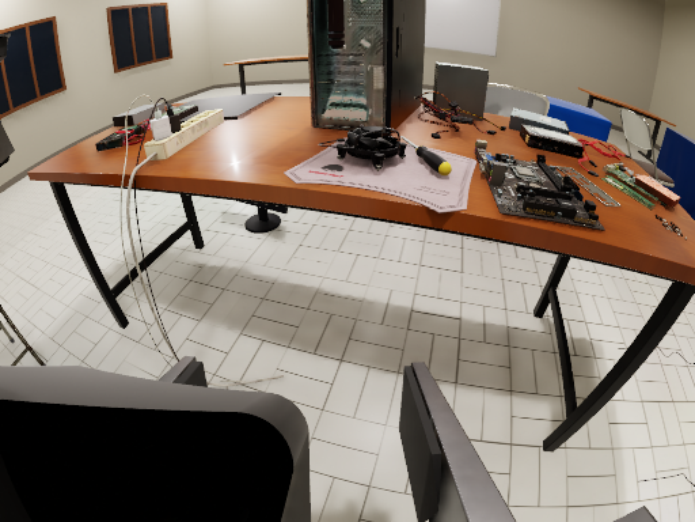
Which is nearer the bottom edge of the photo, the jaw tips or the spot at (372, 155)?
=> the jaw tips
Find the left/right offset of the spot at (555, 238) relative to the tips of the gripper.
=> 29 centimeters right
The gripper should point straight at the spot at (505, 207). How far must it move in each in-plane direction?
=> 23 centimeters right; 5 centimeters up
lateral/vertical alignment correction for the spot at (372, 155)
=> 5 centimeters right; 12 centimeters up
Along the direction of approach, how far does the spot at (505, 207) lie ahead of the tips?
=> around 33 centimeters
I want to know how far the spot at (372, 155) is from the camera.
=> around 49 centimeters
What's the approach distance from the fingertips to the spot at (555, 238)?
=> around 29 centimeters
